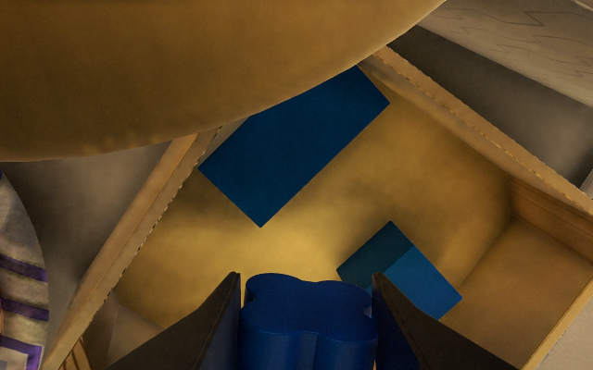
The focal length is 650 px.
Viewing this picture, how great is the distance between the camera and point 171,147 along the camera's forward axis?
21.9 centimetres

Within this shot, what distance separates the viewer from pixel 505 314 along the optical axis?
0.749 ft

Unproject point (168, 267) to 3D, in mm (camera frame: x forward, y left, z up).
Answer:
(241, 48, -31)

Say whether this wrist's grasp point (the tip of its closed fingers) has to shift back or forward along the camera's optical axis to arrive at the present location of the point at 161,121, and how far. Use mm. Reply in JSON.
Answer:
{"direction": "back", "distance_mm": 138}

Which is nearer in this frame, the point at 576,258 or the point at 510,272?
the point at 576,258

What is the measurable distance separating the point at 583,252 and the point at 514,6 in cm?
11.1

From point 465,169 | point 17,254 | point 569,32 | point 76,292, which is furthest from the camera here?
point 465,169

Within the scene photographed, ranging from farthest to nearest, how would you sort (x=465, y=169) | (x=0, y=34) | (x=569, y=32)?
(x=465, y=169)
(x=569, y=32)
(x=0, y=34)

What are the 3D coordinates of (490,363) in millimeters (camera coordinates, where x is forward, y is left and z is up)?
(119, -35, -33)

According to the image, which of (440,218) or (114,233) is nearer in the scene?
(114,233)

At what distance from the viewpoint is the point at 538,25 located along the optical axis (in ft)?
0.451

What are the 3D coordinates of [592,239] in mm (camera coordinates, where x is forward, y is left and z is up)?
(202, -92, -17)

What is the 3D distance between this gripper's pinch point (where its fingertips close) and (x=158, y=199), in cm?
4.8

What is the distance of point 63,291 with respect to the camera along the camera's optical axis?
24.2cm

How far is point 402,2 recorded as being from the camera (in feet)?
0.120

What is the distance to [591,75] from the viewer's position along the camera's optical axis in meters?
0.175

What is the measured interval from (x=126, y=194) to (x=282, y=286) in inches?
3.31

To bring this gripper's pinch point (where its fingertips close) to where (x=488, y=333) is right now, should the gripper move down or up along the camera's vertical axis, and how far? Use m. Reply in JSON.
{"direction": "down", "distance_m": 0.023}

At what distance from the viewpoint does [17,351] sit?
204 mm

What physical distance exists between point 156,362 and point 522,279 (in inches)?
6.07

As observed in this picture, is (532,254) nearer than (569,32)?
No

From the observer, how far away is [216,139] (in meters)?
0.218

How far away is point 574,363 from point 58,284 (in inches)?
7.81

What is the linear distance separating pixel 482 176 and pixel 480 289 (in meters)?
0.043

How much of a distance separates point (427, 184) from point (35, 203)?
0.145m

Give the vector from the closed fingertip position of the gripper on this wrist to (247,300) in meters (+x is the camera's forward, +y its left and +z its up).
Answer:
(0.001, 0.017, -0.002)

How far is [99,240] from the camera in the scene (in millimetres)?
239
